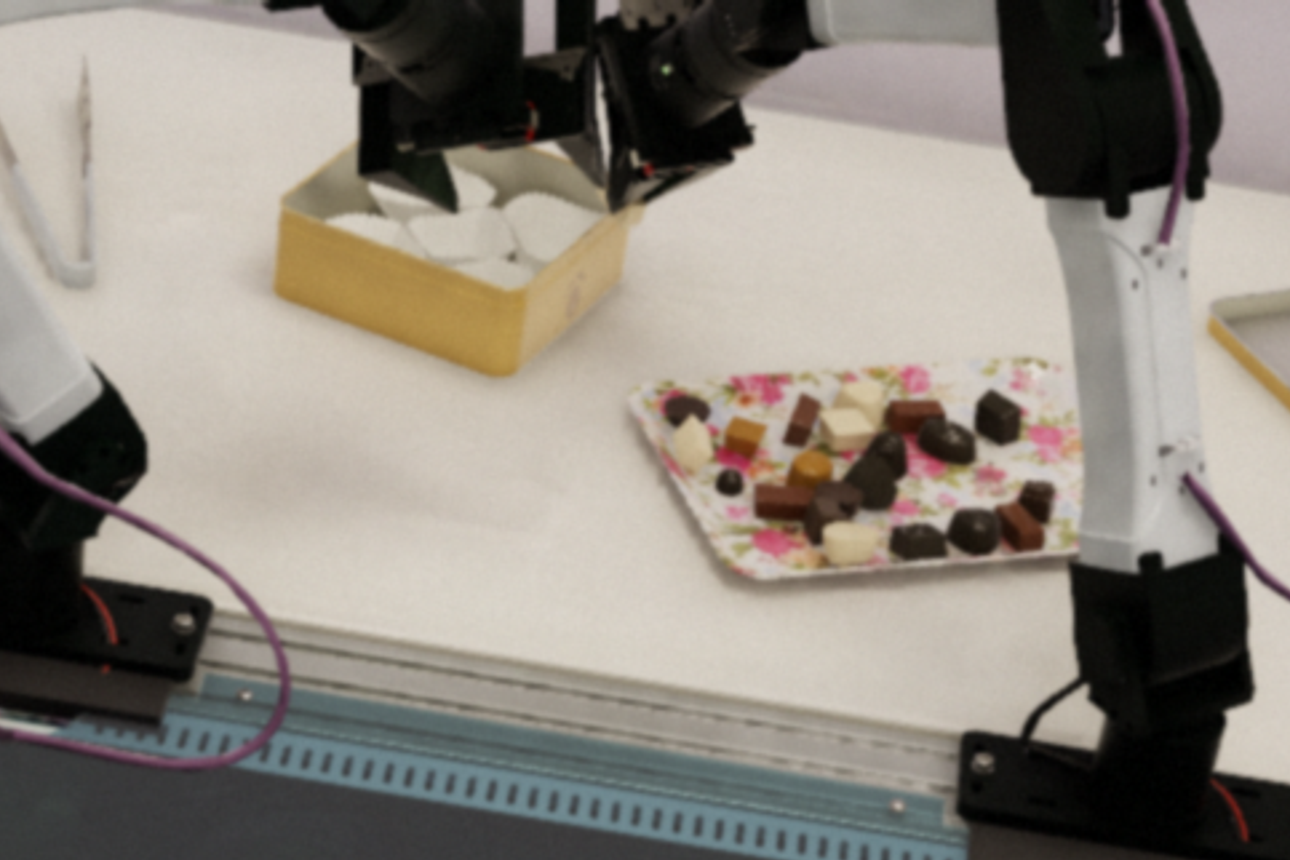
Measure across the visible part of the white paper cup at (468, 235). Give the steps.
Actual span ≈ 6.0 cm
Opposite edges: (419, 243), (509, 230)
Span in pixels = √((509 - 419)² + (243 - 230)²) = 91 px
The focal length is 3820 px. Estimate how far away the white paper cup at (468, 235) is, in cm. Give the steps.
Depth = focal length · actual span / span in pixels = 3820 · 6.0 / 91 = 251.9 cm
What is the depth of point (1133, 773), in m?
2.002
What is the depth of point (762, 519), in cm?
224.5
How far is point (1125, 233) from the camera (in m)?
1.919
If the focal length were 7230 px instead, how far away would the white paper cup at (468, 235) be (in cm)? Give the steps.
Depth = focal length · actual span / span in pixels = 7230 · 6.0 / 91 = 476.7 cm
